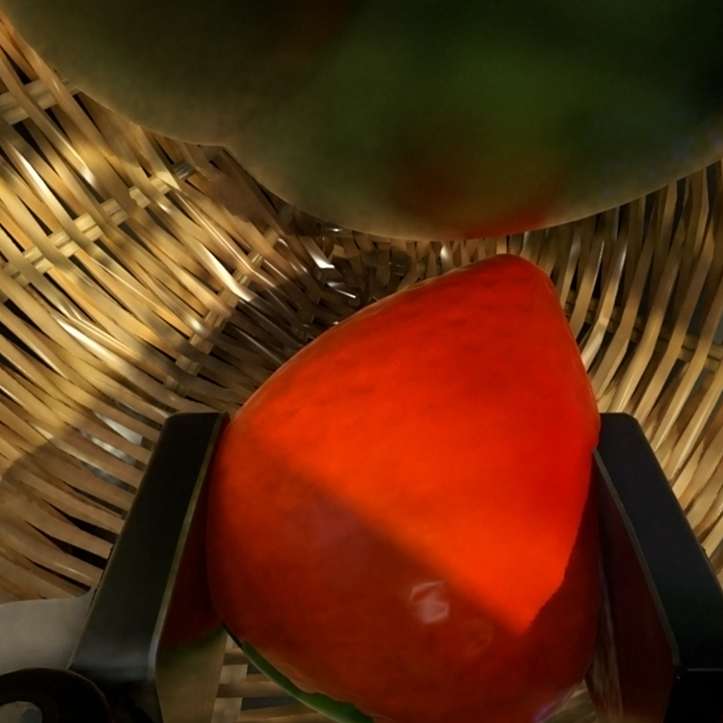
(1) which is deeper the red toy food at x=464, y=460 or the small wicker basket at x=289, y=261
Solution: the small wicker basket
(2) Which one is farther, camera-wise: point x=334, y=696 or point x=47, y=72?
Solution: point x=47, y=72
(3) Seen from the camera, which is farther off, point x=180, y=364 or point x=479, y=521?
Solution: point x=180, y=364
